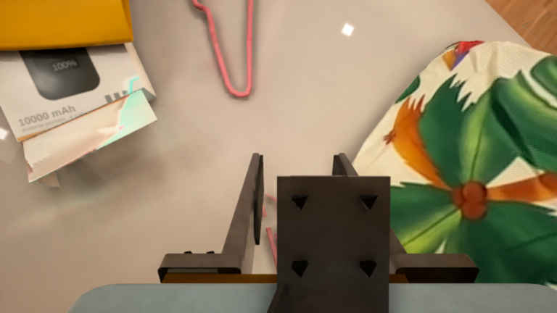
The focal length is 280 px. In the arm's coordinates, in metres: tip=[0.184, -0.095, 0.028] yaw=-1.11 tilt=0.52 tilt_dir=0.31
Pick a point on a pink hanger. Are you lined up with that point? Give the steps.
Pink hanger: at (249, 15)
Going straight down, the gripper lands at: (285, 173)
Gap right in the image ≈ -0.035 m
Gap up in the image ≈ 0.143 m
Image right, in the arm's axes = (cos(yaw), sin(yaw)) = (cos(-1.11), sin(-1.11)) = (0.445, -0.896)
Image up, in the arm's axes = (-sin(yaw), cos(yaw)) = (0.896, 0.445)
Move = gap right × image right + gap up × image up = -0.035 × (0.445, -0.896) + 0.143 × (0.896, 0.445) = (0.113, 0.095) m
New position = tip + move = (0.184, -0.095) + (0.113, 0.095) = (0.297, 0.000) m
Distance to move = √(0.113² + 0.095²) = 0.148 m
Lined up (within 0.02 m)? 0.148 ≥ 0.02, so no
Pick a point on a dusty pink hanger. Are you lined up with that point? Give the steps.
Dusty pink hanger: at (267, 230)
Going straight down, the gripper lands at: (285, 173)
Gap right in the image ≈ -0.017 m
Gap up in the image ≈ -0.050 m
Image right, in the arm's axes = (cos(yaw), sin(yaw)) = (cos(-1.11), sin(-1.11)) = (0.445, -0.896)
Image up, in the arm's axes = (-sin(yaw), cos(yaw)) = (0.896, 0.445)
Move = gap right × image right + gap up × image up = -0.017 × (0.445, -0.896) + (-0.050) × (0.896, 0.445) = (-0.052, -0.007) m
New position = tip + move = (0.184, -0.095) + (-0.052, -0.007) = (0.132, -0.102) m
Distance to move = √((-0.052)² + (-0.007)²) = 0.052 m
Lined up (within 0.02 m)? 0.052 ≥ 0.02, so no
